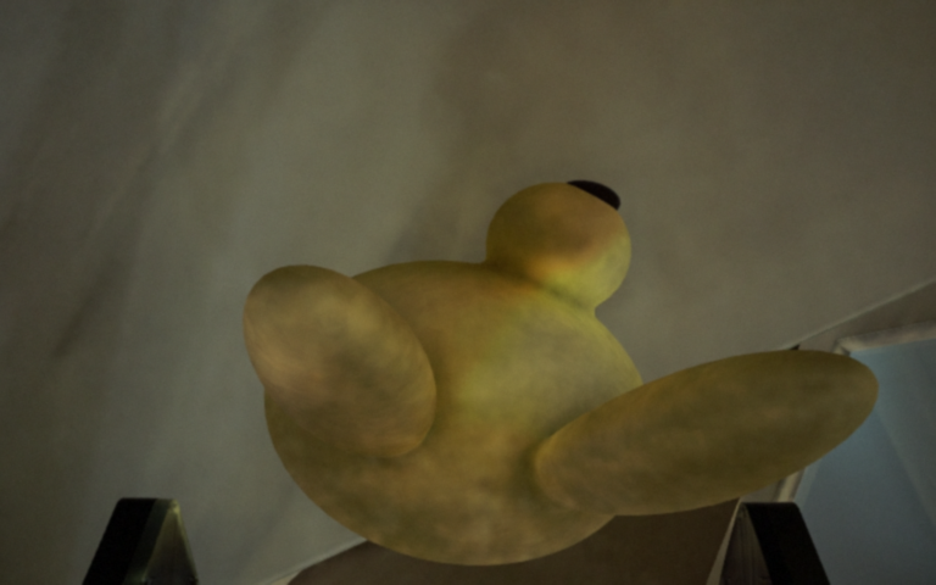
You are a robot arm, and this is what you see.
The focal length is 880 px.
Prompt: Give me the fingertip distance to the spot at [796, 267]. Measure in inches.
Response: 4.7

Prompt: Please report the left/right offset of the spot at [366, 213] from the gripper. Measure in inches. Use signs: + is left.
Response: +0.9

Prompt: how far is the spot at [366, 213] in front of gripper along the direction its pointing
Measure in inches.
Response: 3.8

Prompt: Measure the sideways offset of the spot at [318, 93] from the jaws. Measure in inches. Count left as positive.
Response: +1.4

Prompt: Determine if the end effector, advanced 7 inches along its pointing direction, would still be short of the spot at [318, 93]. Answer yes or no.
Response: No.

